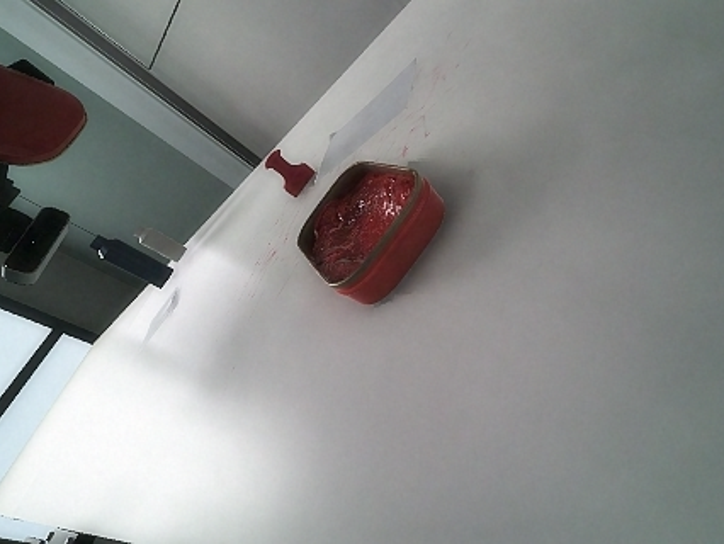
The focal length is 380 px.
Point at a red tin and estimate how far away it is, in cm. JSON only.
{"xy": [374, 203], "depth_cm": 28.0}
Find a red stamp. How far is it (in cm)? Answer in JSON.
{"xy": [298, 174], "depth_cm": 47.3}
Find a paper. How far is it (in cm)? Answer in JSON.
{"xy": [364, 133], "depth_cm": 41.4}
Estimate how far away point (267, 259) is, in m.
0.431
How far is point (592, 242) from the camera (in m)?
0.136
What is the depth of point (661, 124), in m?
0.141
